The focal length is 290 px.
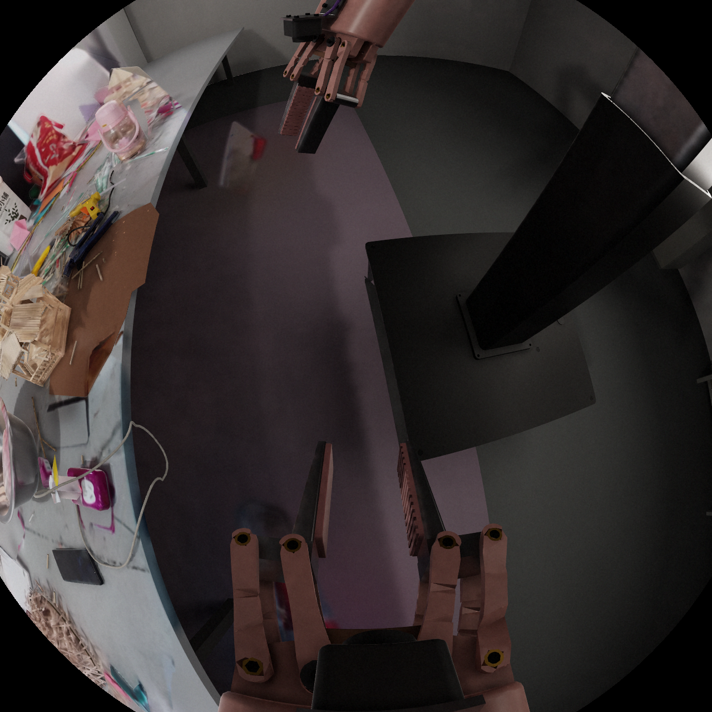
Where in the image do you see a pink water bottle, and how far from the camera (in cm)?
(123,145), 48.2 cm

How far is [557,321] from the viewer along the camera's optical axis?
674 mm

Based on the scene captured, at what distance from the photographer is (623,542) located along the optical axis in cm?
73.4

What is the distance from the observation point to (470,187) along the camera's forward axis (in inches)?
48.42

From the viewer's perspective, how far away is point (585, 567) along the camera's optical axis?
2.387 feet

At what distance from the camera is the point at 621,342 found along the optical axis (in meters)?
1.001

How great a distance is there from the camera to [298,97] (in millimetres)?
193

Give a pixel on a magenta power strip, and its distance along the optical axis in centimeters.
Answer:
[99,496], 28.2 centimeters

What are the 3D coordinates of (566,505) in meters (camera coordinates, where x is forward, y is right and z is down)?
(0.820, 0.834, 0.594)

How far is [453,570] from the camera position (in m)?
0.071

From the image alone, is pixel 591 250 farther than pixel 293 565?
Yes

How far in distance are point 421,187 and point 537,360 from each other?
40.32 inches

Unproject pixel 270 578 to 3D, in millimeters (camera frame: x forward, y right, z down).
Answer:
(87, -34, 88)

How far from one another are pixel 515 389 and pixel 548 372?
4.70 inches

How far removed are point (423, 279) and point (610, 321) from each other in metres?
1.137

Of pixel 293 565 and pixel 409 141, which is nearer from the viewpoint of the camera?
pixel 293 565

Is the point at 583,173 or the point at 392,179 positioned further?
the point at 392,179

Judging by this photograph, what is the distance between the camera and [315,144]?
21.7 centimetres

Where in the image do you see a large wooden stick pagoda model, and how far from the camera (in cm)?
(43, 345), 31.7 cm

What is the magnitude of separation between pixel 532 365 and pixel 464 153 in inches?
54.98
